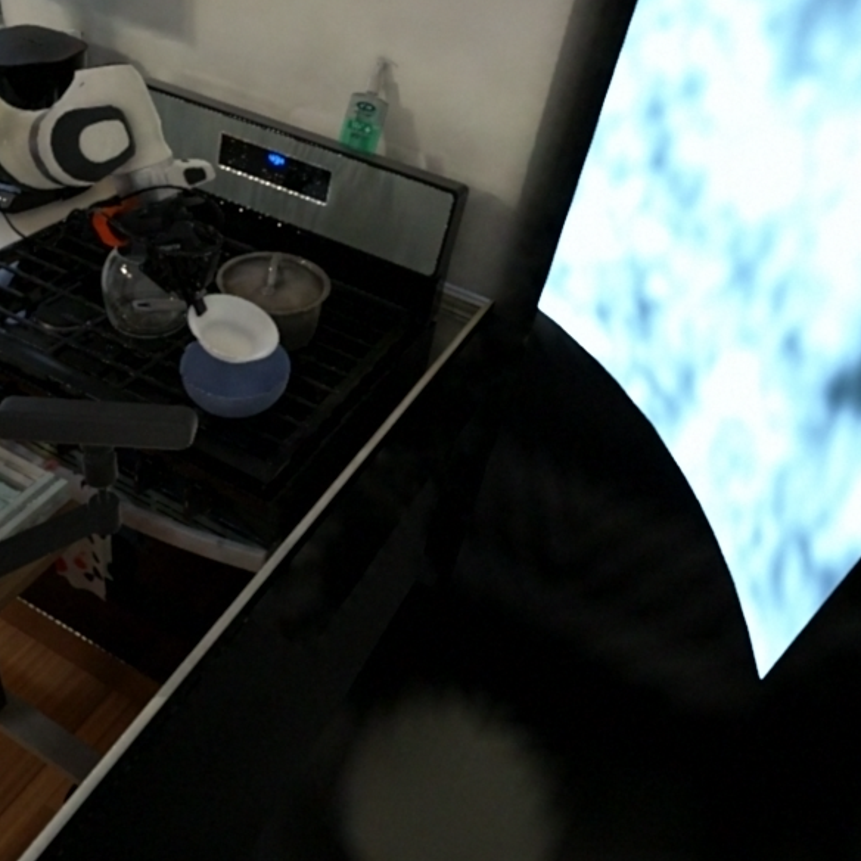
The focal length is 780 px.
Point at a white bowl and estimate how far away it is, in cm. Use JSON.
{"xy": [243, 333], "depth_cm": 120.1}
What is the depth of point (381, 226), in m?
1.486
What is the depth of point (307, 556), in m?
1.074
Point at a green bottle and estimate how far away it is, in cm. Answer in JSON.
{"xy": [369, 120], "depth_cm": 145.4}
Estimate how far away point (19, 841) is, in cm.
154.8
